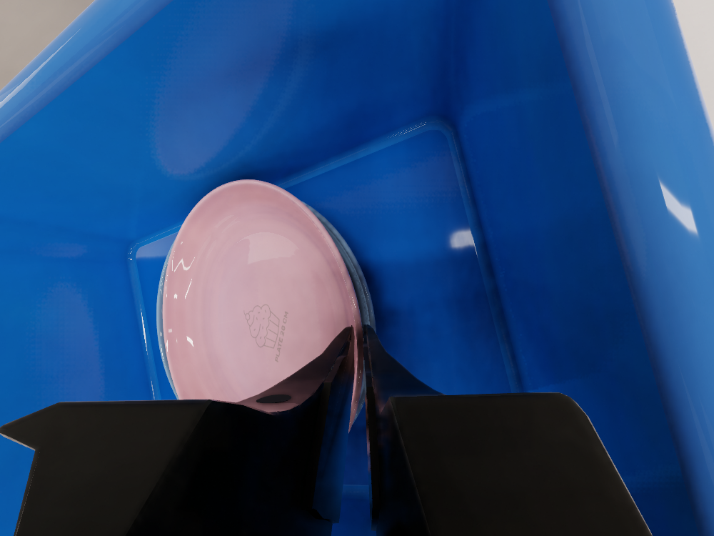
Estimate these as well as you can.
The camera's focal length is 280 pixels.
[request] Which sits further from the lens, the spot at pixel (2,226) or the spot at pixel (427,178)? Answer in a sentence.
[reply] Of the two, the spot at pixel (427,178) and the spot at pixel (2,226), the farther is the spot at pixel (2,226).
[request] How do the spot at pixel (605,240) and the spot at pixel (415,154) compare, which is closer to the camera? Answer in a sentence.
[reply] For the spot at pixel (605,240) versus the spot at pixel (415,154), closer to the camera is the spot at pixel (605,240).
[request] So how far away from us is the spot at pixel (111,369) in this picture? Roughly is fine. Answer in a sentence.
[reply] The estimated depth of the spot at pixel (111,369) from the camera is 26 centimetres.
[request] how far away is the spot at pixel (168,72) from the camera in this shot
Roughly is fine. Answer in a sentence.
[reply] The depth at the spot at pixel (168,72) is 13 centimetres.
[request] In this picture, how far from the camera is the spot at pixel (14,514)? Roughly is fine. Answer in a sentence.
[reply] From the viewpoint of this photo, the spot at pixel (14,514) is 20 centimetres away.
[request] Tell me how far it is between the spot at pixel (14,514) and the spot at pixel (415,154). Roughly is fine. Answer in a sentence.
[reply] The distance of the spot at pixel (14,514) from the spot at pixel (415,154) is about 37 centimetres.
